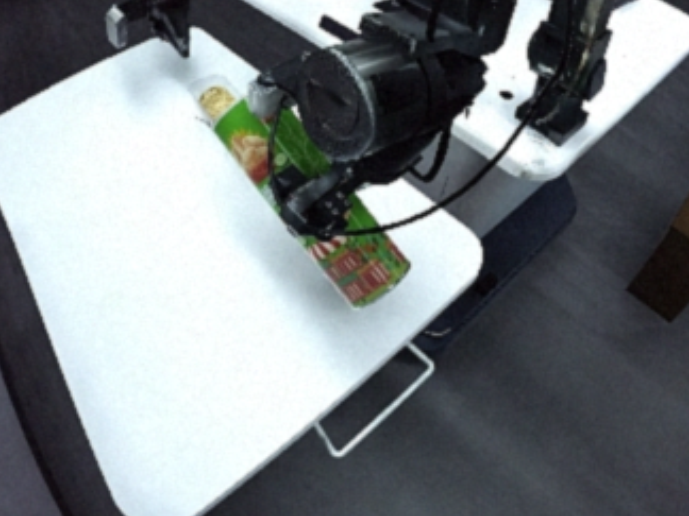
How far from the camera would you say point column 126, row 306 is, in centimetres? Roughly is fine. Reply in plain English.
The distance between the camera and point column 126, row 306 comes out to 50 centimetres.
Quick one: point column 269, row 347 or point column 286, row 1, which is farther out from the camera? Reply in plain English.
Given point column 286, row 1 and point column 269, row 347, the farther one from the lens is point column 286, row 1.
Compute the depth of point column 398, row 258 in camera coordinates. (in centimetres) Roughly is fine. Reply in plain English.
From the lens, point column 398, row 258 is about 43 centimetres away.
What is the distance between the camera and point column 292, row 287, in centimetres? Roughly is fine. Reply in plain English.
Looking through the camera, point column 292, row 287 is about 51 centimetres away.
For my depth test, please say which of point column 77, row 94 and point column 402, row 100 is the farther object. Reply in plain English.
Of point column 77, row 94 and point column 402, row 100, the camera is farther from point column 77, row 94.
